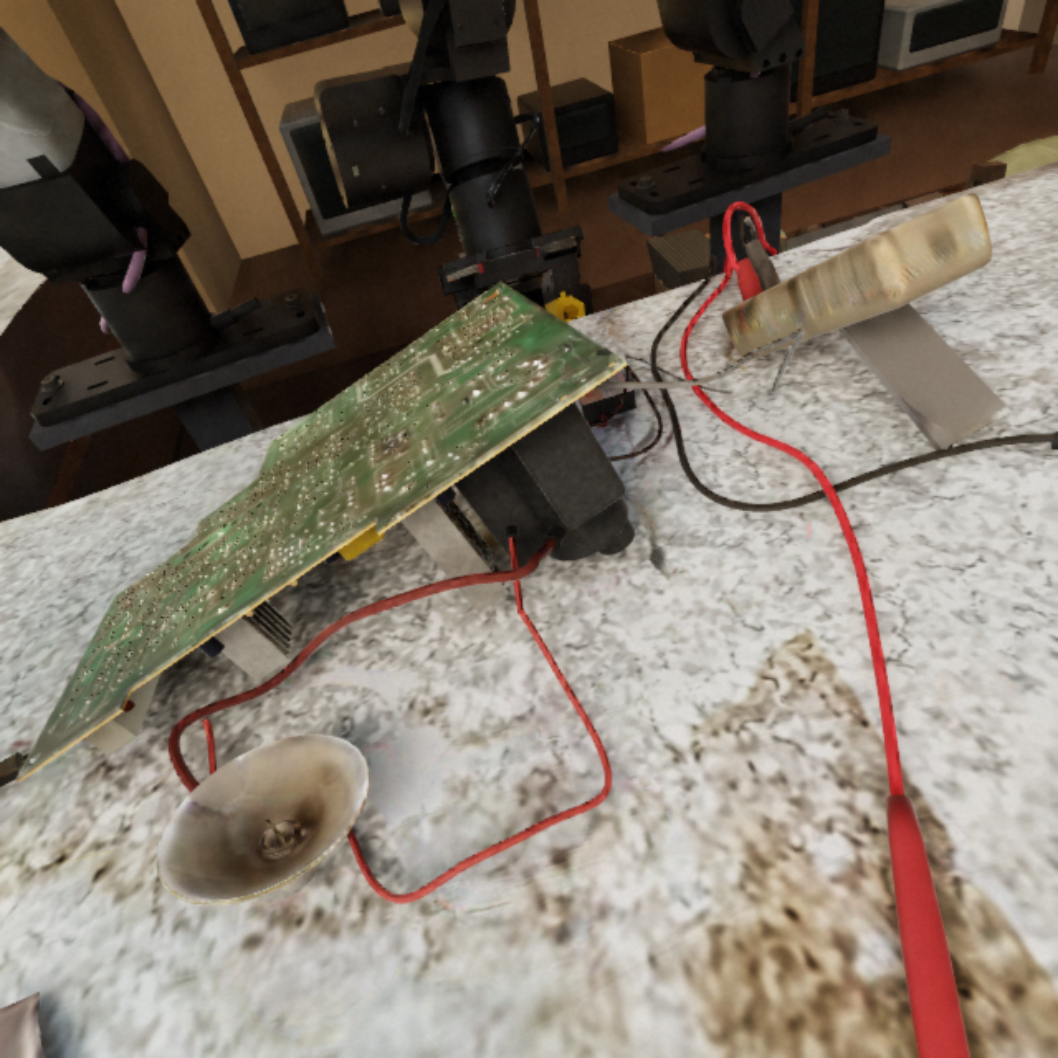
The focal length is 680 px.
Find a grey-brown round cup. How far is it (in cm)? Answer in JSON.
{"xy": [262, 852], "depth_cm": 19.7}
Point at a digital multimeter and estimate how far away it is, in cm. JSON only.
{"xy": [959, 238], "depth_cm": 26.0}
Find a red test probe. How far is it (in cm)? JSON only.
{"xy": [936, 1040], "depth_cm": 14.4}
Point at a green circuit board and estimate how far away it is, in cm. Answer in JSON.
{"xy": [526, 440], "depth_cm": 22.7}
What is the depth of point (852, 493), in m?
0.28
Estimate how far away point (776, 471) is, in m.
0.29
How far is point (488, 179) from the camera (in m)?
0.45
